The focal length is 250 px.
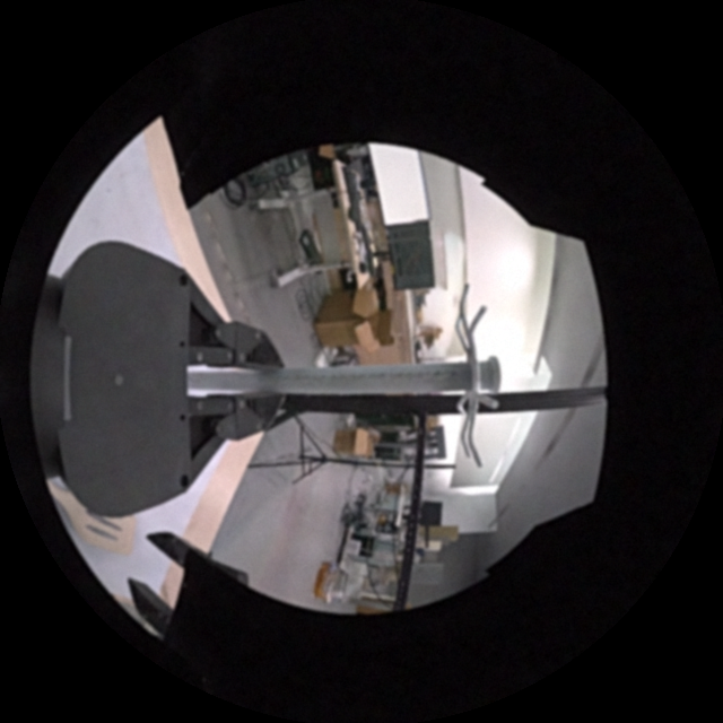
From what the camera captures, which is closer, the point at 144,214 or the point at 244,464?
the point at 144,214

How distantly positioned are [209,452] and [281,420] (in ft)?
4.54

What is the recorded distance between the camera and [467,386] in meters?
0.14

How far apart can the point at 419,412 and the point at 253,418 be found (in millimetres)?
1161

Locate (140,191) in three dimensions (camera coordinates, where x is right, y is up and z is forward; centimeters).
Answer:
(-35.2, 27.1, 22.2)

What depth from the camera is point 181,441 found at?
0.07 m

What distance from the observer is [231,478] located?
46.5 centimetres

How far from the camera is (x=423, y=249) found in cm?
159.4

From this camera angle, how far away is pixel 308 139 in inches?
0.44

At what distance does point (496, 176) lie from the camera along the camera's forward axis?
1.1 centimetres

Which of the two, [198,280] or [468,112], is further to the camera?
[198,280]

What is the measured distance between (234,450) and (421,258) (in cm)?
163.1

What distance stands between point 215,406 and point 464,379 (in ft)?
0.45

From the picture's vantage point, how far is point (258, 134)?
1.1cm

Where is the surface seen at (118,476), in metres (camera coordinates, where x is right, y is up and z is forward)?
(-0.062, -0.029, 0.038)

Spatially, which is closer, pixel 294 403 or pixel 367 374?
pixel 367 374

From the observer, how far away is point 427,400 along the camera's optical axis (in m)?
1.25

